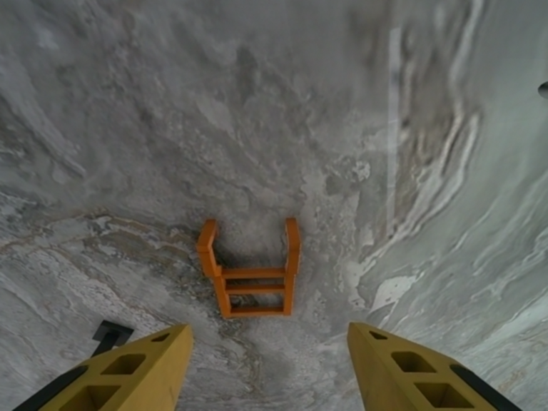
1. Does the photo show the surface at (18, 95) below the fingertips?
No.
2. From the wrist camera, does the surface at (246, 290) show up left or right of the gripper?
Left, judging by the image.
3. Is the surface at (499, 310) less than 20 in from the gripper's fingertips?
yes
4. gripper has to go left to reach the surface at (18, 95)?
yes
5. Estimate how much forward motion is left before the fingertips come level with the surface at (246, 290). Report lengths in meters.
Approximately 0.019 m.
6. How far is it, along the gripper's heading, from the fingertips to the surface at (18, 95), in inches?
That'd be 0.3 in.
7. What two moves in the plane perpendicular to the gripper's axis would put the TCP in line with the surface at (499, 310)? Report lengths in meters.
Move the gripper 0.159 m to the right and 0.029 m down.
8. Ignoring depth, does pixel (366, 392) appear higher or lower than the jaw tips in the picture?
Pixel (366, 392) is lower in the picture.
